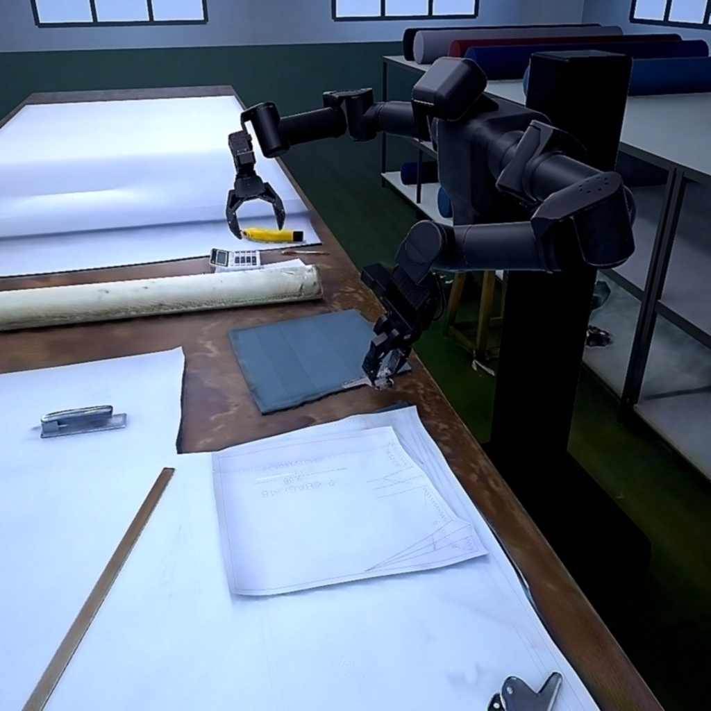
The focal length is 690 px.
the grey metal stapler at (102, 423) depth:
135 centimetres
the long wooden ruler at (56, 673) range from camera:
87 centimetres
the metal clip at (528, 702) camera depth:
81 centimetres
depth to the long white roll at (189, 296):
177 centimetres
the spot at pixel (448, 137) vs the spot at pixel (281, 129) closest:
The spot at pixel (448, 137)
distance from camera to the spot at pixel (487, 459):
126 centimetres
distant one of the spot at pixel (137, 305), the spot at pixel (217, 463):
The spot at pixel (137, 305)
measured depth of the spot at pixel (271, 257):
218 centimetres
